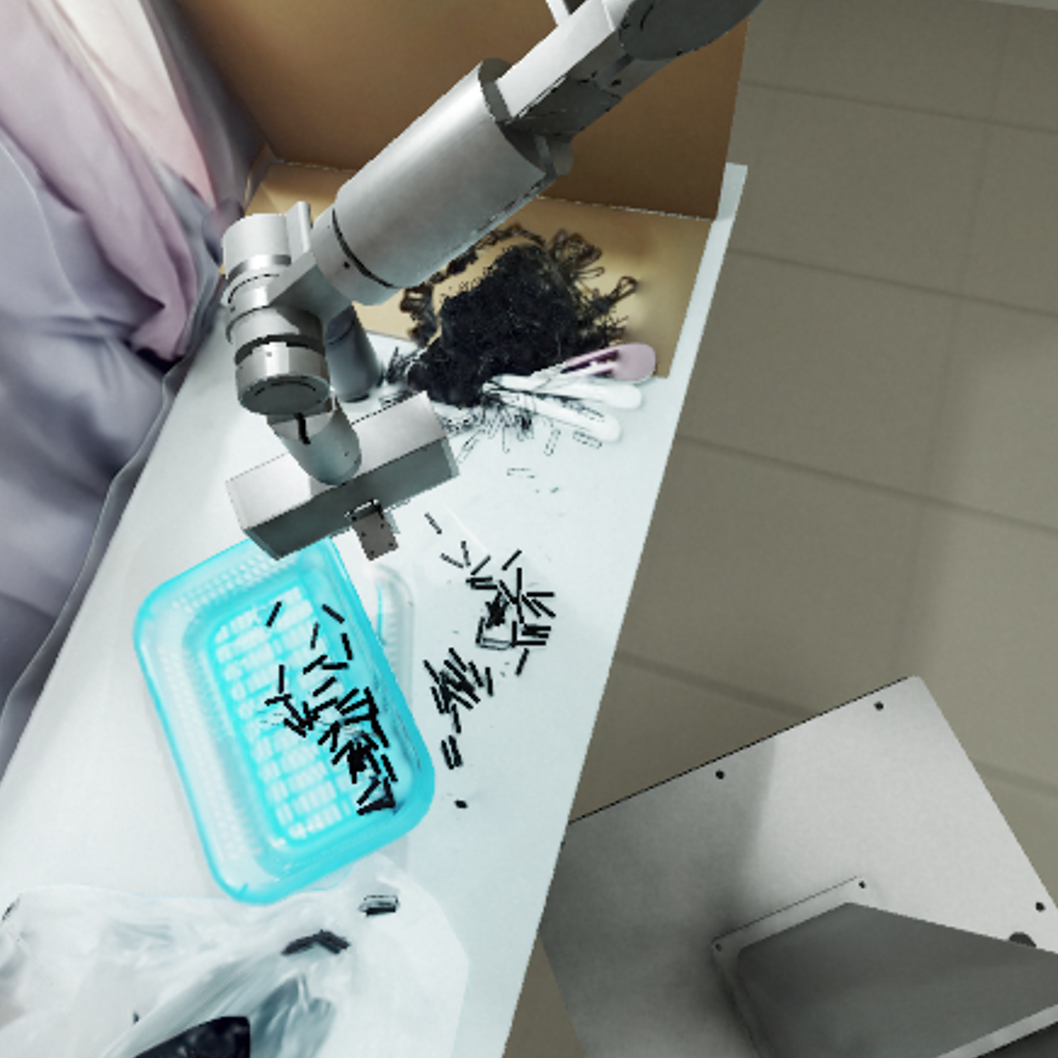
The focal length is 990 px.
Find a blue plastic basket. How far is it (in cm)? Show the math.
Pixel: (277, 833)
Endpoints: (206, 560), (344, 868)
Size in pixels = √((344 − 206)² + (868 − 560)²) = 338 px
Physical size ≈ 29.2 cm
Depth = focal length × physical size ÷ size in pixels = 990 × 29.2 ÷ 338 = 85.5 cm
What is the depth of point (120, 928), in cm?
80.3
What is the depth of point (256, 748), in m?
0.90
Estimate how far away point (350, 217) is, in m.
0.53
